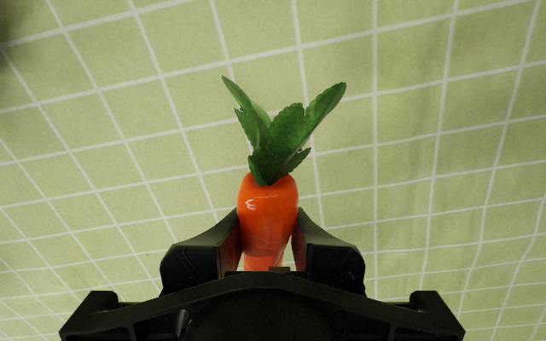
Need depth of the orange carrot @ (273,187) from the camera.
14.4 centimetres
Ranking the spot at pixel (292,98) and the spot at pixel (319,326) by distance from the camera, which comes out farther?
The spot at pixel (292,98)
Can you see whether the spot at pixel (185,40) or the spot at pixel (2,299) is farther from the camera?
The spot at pixel (2,299)
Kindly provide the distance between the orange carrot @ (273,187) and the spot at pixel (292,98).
7.6 centimetres
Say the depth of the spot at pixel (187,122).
20.0 centimetres
